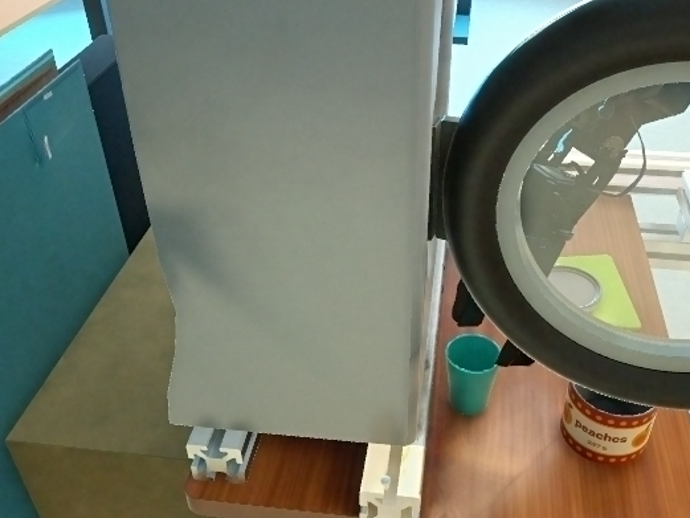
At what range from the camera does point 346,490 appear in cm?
51.6

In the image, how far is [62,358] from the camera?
0.850 metres

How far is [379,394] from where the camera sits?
0.465m

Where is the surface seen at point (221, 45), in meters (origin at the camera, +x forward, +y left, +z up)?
(0.346, 0.057, 0.099)

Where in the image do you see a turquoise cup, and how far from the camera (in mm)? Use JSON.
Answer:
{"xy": [474, 392], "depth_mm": 547}

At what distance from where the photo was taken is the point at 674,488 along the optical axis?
1.661ft

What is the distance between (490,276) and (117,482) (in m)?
0.517

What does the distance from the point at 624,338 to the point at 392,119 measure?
20.1 centimetres

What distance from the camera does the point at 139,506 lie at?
789mm

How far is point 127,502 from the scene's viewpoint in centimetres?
78.8

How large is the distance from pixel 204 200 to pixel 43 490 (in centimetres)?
54.4

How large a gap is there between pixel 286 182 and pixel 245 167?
2.2 centimetres

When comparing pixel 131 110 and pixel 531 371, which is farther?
pixel 531 371

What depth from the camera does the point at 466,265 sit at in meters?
0.427

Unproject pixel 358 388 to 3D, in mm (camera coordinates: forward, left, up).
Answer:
(465, -9, -82)

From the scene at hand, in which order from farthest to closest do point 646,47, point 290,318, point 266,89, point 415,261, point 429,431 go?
1. point 429,431
2. point 290,318
3. point 415,261
4. point 266,89
5. point 646,47

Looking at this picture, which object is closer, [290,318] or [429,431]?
[290,318]

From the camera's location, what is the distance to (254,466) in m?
0.535
